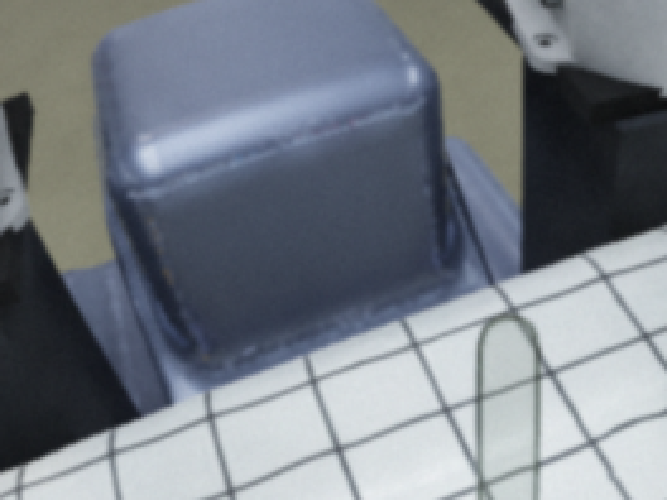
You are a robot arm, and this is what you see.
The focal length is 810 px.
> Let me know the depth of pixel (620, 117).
~447 millimeters.
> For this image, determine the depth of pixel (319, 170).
~476 millimeters.
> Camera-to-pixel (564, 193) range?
~554 millimeters.
